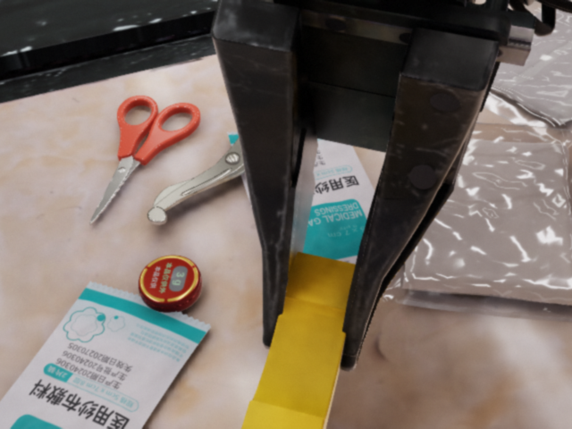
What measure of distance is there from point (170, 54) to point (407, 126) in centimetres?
28.9

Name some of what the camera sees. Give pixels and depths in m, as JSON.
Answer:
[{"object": "orange handled small scissors", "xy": [153, 145], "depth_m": 0.387}, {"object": "black handled bandage scissors", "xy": [224, 173], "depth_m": 0.365}, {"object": "small red disc", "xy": [160, 284], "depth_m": 0.323}]

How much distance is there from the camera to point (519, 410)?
11.32 inches

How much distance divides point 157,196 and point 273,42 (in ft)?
0.58

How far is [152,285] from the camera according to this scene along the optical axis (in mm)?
323

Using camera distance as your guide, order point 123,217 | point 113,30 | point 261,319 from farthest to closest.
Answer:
point 113,30, point 123,217, point 261,319

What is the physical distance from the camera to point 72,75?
1.496 feet

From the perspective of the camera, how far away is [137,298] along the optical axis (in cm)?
32.5

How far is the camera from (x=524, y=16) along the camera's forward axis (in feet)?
0.64

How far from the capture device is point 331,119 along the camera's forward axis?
0.27 meters

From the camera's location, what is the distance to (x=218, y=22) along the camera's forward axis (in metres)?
0.20

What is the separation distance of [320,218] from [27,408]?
147 millimetres

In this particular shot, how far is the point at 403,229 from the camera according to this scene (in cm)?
23.0

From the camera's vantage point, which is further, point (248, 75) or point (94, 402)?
point (94, 402)

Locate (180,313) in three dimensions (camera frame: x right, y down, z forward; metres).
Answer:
(-0.044, 0.041, 0.320)

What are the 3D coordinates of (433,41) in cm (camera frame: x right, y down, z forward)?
(3.7, -4.3, 19.1)

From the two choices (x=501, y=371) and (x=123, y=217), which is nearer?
(x=501, y=371)

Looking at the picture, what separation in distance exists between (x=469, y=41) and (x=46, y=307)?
219mm
